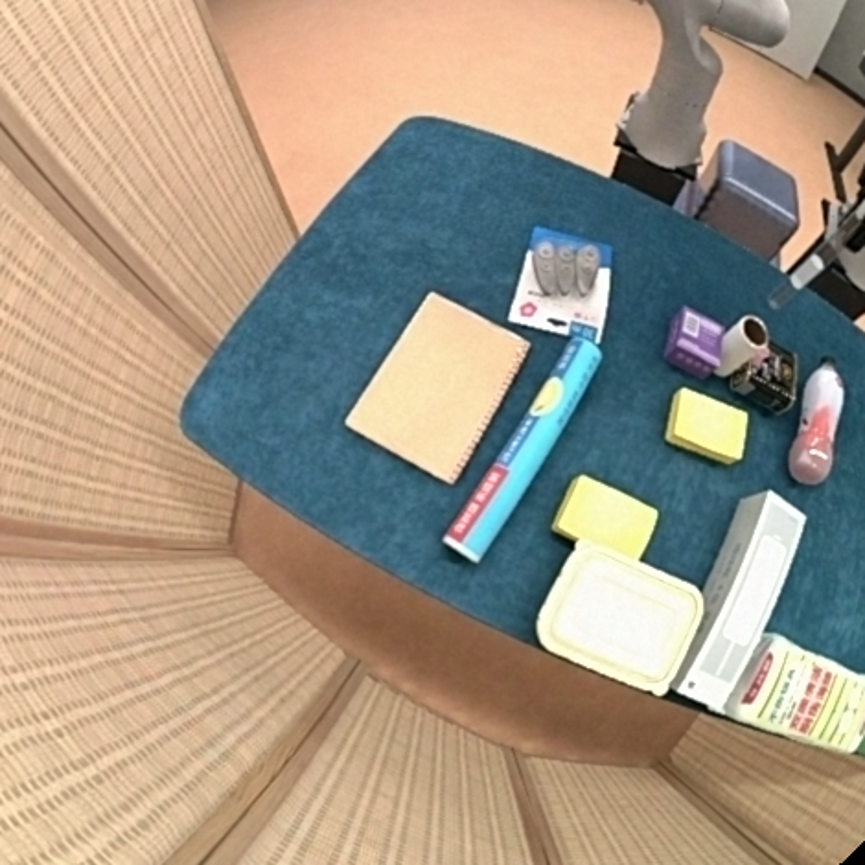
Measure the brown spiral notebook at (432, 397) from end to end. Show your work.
Actual span ≈ 20.8 cm
Edge pixels: (400, 456), (478, 316)
Span in pixels = √((478 − 400)² + (456 − 316)²) = 160 px
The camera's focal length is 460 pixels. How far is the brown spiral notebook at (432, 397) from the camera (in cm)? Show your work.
Depth = focal length × actual span ÷ span in pixels = 460 × 20.8 ÷ 160 = 59.8 cm
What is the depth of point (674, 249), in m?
0.61
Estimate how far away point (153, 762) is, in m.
0.33
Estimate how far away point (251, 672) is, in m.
0.67
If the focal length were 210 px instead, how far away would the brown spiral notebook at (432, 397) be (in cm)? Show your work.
Depth = focal length × actual span ÷ span in pixels = 210 × 20.8 ÷ 160 = 27.3 cm
